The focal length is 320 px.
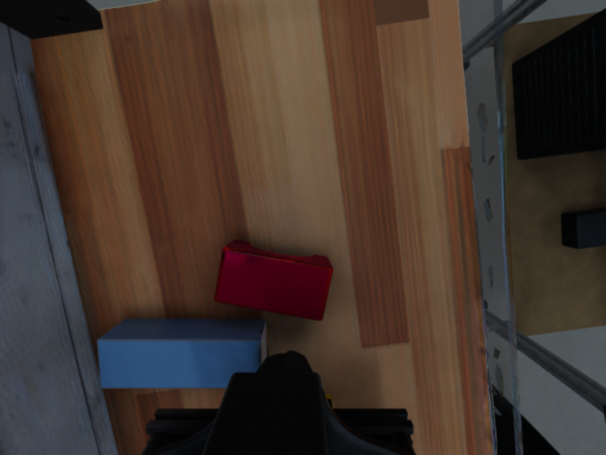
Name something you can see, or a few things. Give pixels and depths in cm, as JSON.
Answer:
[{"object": "red block", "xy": [237, 282], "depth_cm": 16.9}, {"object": "blue block", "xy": [185, 344], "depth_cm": 17.4}]

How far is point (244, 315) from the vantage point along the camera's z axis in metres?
0.203

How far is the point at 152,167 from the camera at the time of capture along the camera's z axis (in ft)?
0.630

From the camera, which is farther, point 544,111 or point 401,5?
point 544,111

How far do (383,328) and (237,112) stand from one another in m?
0.160

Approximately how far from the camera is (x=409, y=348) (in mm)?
206

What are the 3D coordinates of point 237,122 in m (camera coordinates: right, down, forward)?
(-0.039, -0.061, 0.189)

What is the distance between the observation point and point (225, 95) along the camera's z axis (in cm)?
18.7

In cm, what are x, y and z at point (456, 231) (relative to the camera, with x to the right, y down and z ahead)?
(9.4, 0.2, 19.7)

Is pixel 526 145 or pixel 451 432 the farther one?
pixel 526 145

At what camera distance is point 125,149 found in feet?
0.625

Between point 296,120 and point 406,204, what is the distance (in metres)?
0.083

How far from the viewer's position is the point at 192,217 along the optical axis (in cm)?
19.6

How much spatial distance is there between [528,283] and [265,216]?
58.5 cm

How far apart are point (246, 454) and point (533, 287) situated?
2.191ft

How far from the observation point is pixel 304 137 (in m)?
0.190

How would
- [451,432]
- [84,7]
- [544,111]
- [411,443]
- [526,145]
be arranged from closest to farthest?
[411,443] < [84,7] < [451,432] < [544,111] < [526,145]

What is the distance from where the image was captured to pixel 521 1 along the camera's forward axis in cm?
43.8
